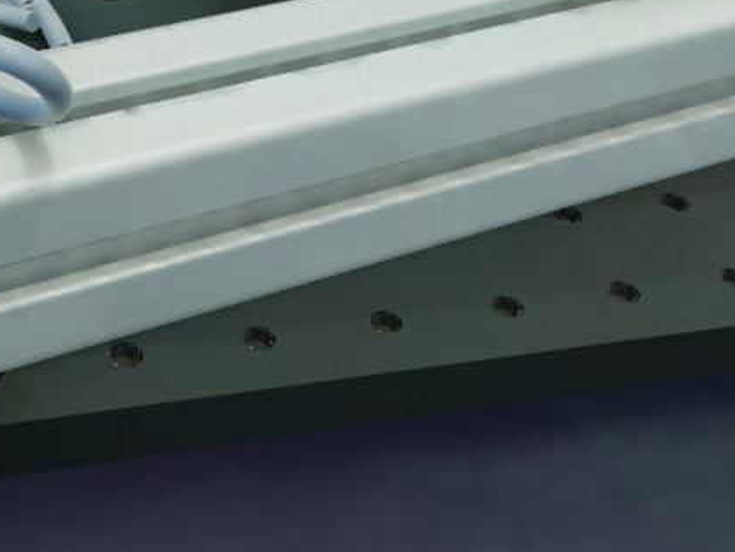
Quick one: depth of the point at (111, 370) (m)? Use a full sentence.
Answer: Measured from the camera, the point at (111, 370) is 0.289 m away.
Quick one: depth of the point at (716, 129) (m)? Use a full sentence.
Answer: Measured from the camera, the point at (716, 129) is 0.359 m away.
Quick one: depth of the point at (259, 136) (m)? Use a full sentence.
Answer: Measured from the camera, the point at (259, 136) is 0.285 m away.
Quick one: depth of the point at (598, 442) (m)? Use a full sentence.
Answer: Measured from the camera, the point at (598, 442) is 0.312 m away.
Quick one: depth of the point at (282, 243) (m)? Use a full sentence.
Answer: Measured from the camera, the point at (282, 243) is 0.304 m away.
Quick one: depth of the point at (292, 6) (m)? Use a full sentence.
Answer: Measured from the camera, the point at (292, 6) is 0.320 m away.
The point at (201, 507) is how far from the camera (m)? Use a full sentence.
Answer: The distance from the camera to the point at (201, 507) is 0.285 m.
